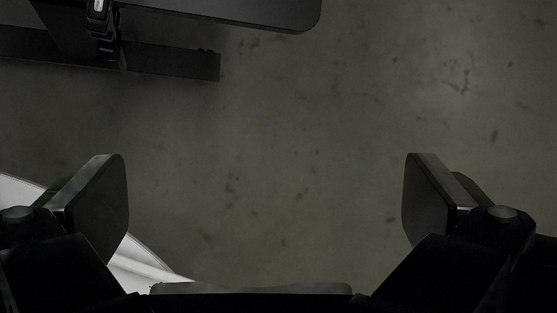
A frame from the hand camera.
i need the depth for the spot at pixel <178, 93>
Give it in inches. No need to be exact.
55

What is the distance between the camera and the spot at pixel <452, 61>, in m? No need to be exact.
1.58

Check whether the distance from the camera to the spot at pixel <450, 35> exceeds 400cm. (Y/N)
N

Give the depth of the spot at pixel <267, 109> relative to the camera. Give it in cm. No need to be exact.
145

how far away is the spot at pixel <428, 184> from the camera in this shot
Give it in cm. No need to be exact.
12

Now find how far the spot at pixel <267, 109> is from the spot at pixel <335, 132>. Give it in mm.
193

